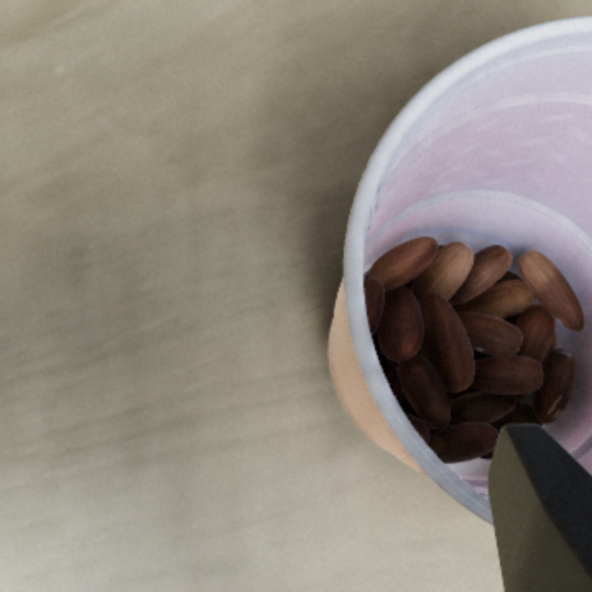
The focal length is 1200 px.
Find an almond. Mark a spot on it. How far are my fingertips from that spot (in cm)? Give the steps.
Where the fingertips would meet: pixel (122, 454), depth ≈ 14.0 cm
Almond: pixel (553, 283), depth ≈ 29.8 cm
Forward = object depth - fingertip depth = 29.8 - 14.0 = 15.8 cm
Right of the fingertips ≈ 10.7 cm
Down from the fingertips ≈ -2.2 cm
Straight-line distance = √(forward² + right² + down²) = √(15.8² + 10.7² + (-2.2)²) = 19.2 cm
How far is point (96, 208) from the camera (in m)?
0.334
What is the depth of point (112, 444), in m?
0.324
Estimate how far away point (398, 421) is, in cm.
20.1
